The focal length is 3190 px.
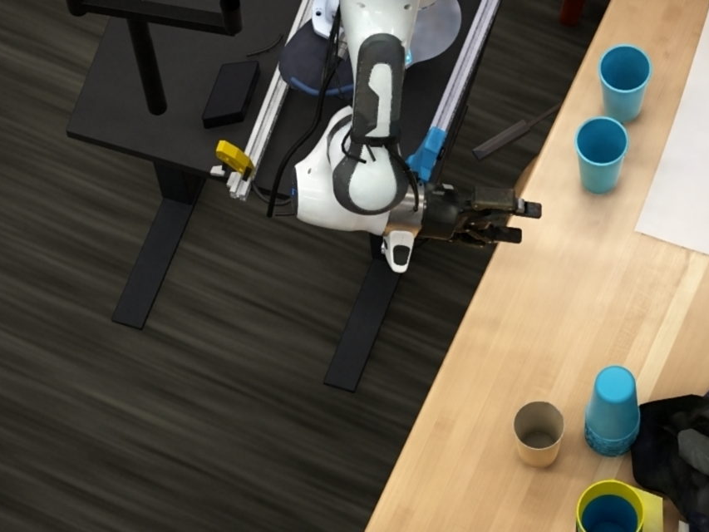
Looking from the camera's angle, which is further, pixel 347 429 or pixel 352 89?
pixel 347 429

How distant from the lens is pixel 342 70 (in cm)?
479.2

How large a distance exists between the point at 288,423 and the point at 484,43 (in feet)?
3.22

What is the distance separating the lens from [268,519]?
5.56 meters

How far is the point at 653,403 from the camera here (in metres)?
4.49

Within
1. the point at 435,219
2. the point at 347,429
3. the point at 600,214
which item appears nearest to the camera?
the point at 435,219

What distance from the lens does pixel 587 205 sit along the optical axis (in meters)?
4.64

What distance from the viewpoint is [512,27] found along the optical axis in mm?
5868

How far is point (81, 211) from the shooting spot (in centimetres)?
578.2

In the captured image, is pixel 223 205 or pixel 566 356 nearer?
pixel 566 356

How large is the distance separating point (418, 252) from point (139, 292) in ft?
1.66

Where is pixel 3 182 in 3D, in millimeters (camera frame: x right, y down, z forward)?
(-639, -152, 5811)

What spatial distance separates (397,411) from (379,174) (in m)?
1.47

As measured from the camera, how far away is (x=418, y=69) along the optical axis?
491.7cm

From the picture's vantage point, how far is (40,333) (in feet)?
18.71

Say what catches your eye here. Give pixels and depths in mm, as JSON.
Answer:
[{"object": "beige cup", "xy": [539, 434], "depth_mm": 4513}, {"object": "light blue cup", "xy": [594, 145], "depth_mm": 4619}]

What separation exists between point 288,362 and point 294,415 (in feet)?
0.32

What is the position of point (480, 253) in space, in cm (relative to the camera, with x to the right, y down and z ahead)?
(22.5, -2.3, 571.3)
